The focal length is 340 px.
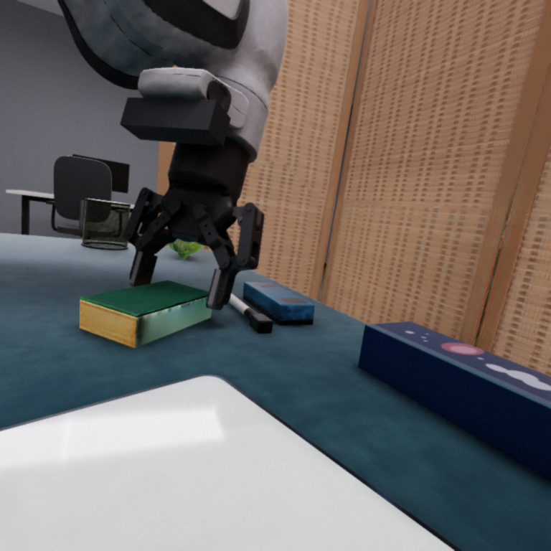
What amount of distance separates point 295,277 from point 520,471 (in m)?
0.861

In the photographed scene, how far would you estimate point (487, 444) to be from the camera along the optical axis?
200mm

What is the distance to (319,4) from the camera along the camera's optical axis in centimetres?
89.1

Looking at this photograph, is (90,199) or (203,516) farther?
(90,199)

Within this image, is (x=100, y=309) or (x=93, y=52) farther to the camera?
(x=93, y=52)

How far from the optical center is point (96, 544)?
105 mm

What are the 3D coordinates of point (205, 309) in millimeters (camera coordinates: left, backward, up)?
(70, -340, -34)

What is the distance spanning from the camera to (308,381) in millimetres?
247

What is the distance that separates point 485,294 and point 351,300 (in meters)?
0.371

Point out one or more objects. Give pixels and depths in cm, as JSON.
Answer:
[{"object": "blue whiteboard eraser", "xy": [288, 310], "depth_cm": 36.2}, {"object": "dark blue long box", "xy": [433, 358], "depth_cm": 22.5}]

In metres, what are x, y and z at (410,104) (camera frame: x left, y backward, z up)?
(-0.314, -0.786, 0.397)

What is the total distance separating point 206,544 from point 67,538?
0.044 meters

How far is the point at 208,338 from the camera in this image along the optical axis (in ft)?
0.981

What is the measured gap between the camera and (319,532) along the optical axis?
0.395 ft

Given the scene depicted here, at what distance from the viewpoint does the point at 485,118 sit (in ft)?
2.061

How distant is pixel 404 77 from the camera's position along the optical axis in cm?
80.8

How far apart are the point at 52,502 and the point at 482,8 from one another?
0.918m

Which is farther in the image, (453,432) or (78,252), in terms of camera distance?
(78,252)
